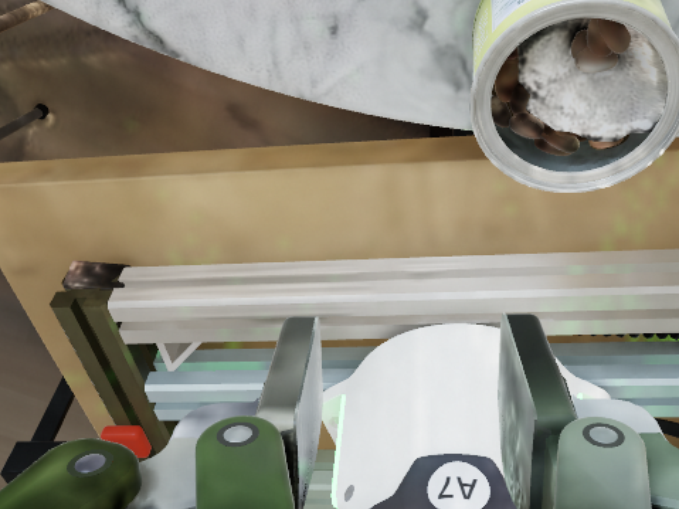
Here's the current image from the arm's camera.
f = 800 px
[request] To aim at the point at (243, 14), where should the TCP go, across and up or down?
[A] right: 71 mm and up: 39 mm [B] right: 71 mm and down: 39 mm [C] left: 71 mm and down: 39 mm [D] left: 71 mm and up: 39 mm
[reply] D
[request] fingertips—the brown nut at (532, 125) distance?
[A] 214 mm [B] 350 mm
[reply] A
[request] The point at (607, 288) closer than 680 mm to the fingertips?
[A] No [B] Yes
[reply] B
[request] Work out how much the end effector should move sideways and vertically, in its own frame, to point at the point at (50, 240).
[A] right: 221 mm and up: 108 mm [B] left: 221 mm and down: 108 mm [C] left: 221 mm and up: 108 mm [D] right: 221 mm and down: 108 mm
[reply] B
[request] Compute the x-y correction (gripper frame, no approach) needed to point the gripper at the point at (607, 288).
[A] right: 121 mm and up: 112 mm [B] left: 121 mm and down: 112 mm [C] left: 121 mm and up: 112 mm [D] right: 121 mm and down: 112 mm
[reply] D
